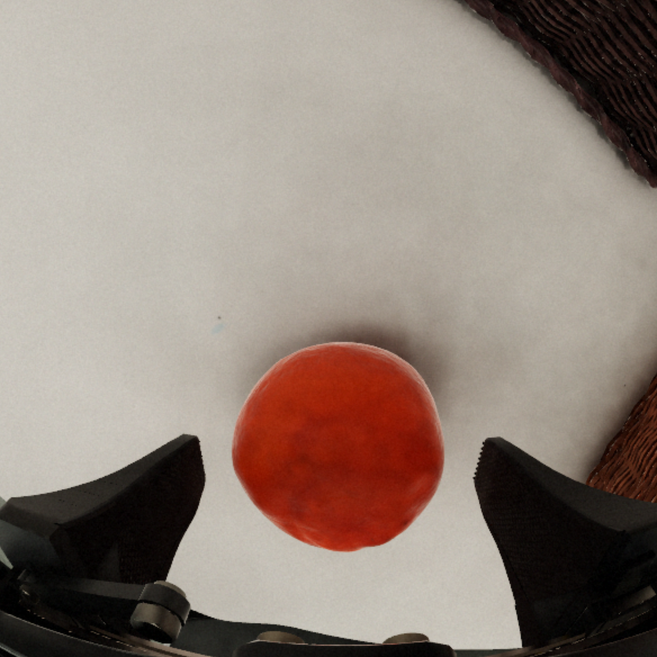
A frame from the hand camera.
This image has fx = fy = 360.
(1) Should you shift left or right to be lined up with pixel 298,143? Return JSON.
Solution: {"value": "left"}
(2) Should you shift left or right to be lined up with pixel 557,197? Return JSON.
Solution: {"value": "right"}
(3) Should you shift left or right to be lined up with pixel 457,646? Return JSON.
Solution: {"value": "right"}
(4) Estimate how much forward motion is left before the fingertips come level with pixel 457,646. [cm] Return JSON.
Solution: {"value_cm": 3.3}
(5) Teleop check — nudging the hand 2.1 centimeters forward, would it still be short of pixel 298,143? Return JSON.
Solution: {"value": true}
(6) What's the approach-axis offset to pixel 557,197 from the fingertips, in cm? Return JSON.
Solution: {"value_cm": 3.5}
